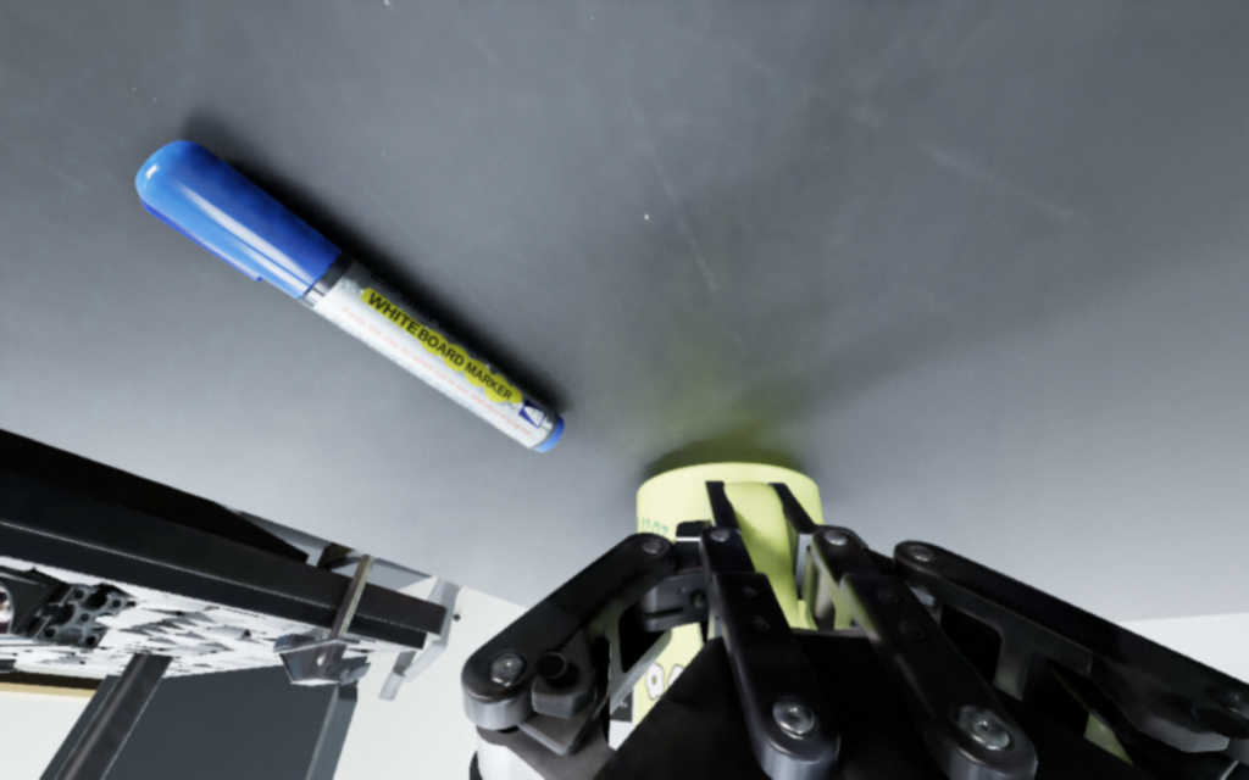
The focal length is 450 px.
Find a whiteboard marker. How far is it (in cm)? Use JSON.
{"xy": [347, 290], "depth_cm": 11.8}
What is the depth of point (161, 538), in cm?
28.3
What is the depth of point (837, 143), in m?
0.100
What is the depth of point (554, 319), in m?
0.144
